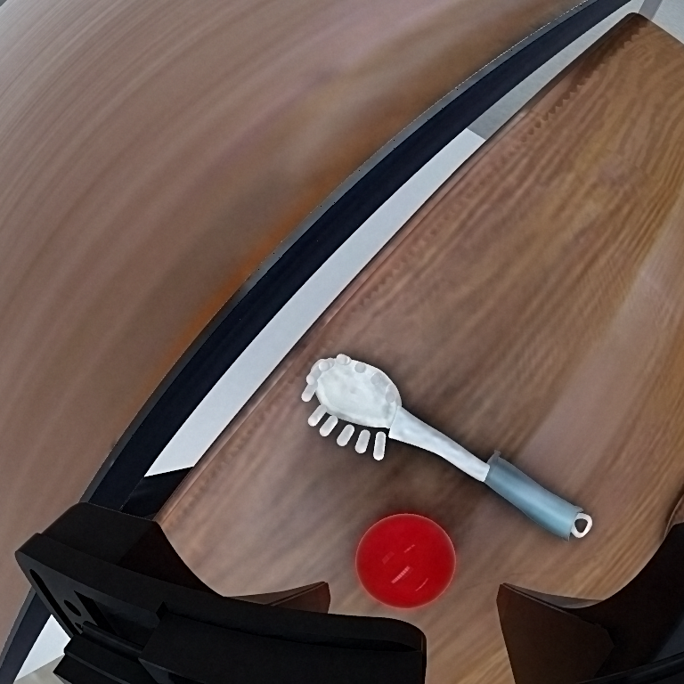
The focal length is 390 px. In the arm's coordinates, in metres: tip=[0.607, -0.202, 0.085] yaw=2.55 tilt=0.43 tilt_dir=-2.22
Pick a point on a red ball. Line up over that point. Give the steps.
Red ball: at (408, 573)
Where the gripper would land: (413, 589)
Offset right in the picture: about -0.003 m
Offset up in the picture: about 0.008 m
Picture right, in the arm's axes = (cos(yaw), sin(yaw)) = (cos(2.55), sin(2.55)) = (-0.830, 0.558)
Picture up, in the arm's axes = (-sin(yaw), cos(yaw)) = (-0.558, -0.830)
Move = offset right * picture right + offset up * picture up = -0.003 * (-0.830, 0.558) + 0.008 * (-0.558, -0.830) = (-0.002, -0.008) m
Target = tip + move = (0.607, -0.202) + (-0.002, -0.008) = (0.605, -0.210) m
Distance to move = sqrt((-0.002)^2 + (-0.008)^2) = 0.008 m
Lined up before moving (within 0.02 m)? 0.008 < 0.02, so yes
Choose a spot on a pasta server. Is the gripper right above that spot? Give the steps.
Pasta server: at (355, 399)
Where the gripper would land: (413, 589)
Offset right in the picture: about -0.029 m
Offset up in the picture: about 0.081 m
Picture right, in the arm's axes = (cos(yaw), sin(yaw)) = (cos(2.55), sin(2.55)) = (-0.830, 0.558)
Picture up, in the arm's axes = (-sin(yaw), cos(yaw)) = (-0.558, -0.830)
Move = offset right * picture right + offset up * picture up = -0.029 * (-0.830, 0.558) + 0.081 * (-0.558, -0.830) = (-0.021, -0.083) m
Target = tip + move = (0.607, -0.202) + (-0.021, -0.083) = (0.586, -0.285) m
Distance to move = sqrt((-0.021)^2 + (-0.083)^2) = 0.086 m
Lined up (within 0.02 m)? 0.086 >= 0.02, so no
